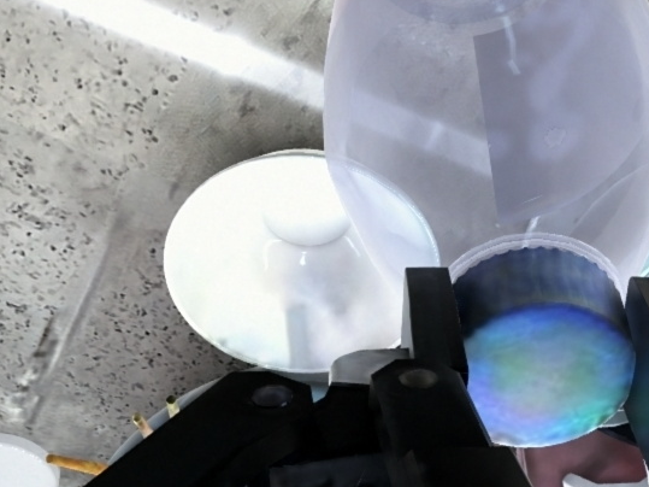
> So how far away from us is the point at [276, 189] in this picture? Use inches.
19.7 in
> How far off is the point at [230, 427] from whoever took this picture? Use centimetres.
11.4 cm
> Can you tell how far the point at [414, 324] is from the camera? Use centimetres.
14.5 cm
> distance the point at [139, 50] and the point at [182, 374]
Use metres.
0.213 m
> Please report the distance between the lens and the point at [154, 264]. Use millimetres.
542 mm
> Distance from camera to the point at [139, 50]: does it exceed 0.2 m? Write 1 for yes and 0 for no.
1
